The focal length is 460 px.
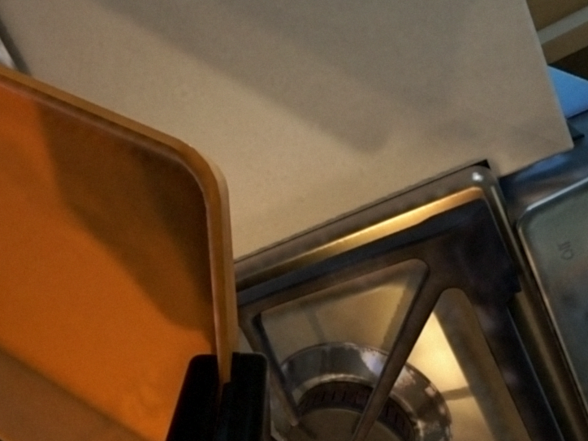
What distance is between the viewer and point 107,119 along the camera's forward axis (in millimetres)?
65

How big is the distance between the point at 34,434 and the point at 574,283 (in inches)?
8.27

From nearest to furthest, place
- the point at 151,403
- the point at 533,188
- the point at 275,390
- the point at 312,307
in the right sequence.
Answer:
the point at 151,403
the point at 533,188
the point at 275,390
the point at 312,307

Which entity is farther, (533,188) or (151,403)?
(533,188)

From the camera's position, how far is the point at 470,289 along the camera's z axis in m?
0.206

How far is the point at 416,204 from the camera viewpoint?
0.227 m

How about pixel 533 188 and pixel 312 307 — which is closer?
pixel 533 188

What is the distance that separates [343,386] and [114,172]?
269 millimetres

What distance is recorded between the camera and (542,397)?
216 millimetres

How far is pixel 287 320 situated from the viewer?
1.084 feet

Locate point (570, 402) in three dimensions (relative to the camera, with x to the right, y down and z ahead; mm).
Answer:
(147, 98, 238)

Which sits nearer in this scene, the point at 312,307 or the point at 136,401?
the point at 136,401

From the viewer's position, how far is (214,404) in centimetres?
7.2

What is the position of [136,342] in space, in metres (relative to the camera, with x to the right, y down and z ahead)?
(-0.035, 0.028, 0.101)

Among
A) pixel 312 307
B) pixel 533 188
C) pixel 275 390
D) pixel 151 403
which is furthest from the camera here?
pixel 312 307

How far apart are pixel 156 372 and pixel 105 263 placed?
2.8 cm

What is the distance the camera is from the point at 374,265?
21.6 cm

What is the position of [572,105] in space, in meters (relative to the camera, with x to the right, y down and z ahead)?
(0.177, -0.071, 0.305)

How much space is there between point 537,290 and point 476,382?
0.414 ft

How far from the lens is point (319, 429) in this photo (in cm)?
30.3

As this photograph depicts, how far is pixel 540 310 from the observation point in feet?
0.745

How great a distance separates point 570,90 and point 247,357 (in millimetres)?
355

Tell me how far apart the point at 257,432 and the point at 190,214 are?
0.040 m
